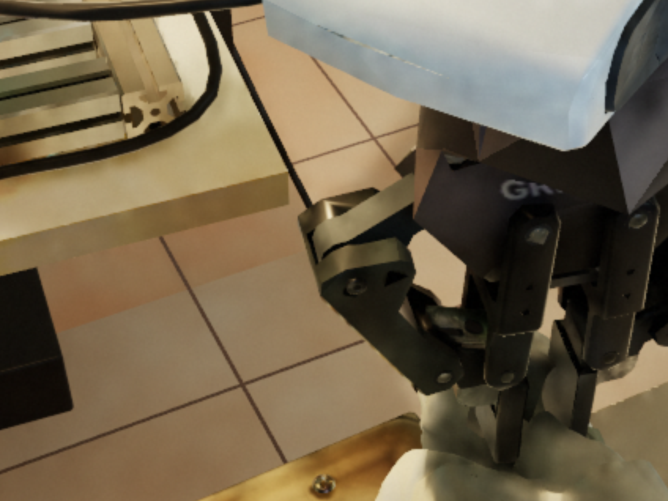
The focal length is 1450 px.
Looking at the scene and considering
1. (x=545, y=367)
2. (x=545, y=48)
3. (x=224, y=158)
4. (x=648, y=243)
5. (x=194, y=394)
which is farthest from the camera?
(x=194, y=394)

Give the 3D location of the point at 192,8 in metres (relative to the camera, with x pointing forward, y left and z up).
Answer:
(0.308, 0.030, 0.051)

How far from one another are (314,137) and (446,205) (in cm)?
182.4

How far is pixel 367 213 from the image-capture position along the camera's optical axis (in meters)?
0.354

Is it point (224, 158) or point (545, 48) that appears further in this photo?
point (224, 158)

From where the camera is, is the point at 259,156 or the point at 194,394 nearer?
the point at 259,156

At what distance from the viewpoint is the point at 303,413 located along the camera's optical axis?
1.782 m

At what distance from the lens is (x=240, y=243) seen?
2.001 m

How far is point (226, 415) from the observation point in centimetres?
178.3

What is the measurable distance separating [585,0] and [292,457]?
1.531m

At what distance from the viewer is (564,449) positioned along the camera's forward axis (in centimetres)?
41.0

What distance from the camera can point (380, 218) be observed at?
1.152ft

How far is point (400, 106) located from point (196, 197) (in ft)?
4.322

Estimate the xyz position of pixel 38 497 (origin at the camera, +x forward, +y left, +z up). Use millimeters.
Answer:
(1701, 343, -286)

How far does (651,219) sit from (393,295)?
2.58 inches

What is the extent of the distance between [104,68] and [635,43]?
733 mm

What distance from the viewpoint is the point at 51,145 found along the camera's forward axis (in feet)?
3.068

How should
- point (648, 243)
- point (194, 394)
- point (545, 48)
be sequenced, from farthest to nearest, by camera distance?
point (194, 394) > point (648, 243) > point (545, 48)

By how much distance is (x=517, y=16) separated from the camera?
0.233 meters

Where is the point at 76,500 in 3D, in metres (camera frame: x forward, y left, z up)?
(1.697, 0.298, -0.289)

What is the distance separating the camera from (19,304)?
5.330ft

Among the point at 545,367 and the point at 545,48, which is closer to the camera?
the point at 545,48

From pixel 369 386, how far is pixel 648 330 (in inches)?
55.95
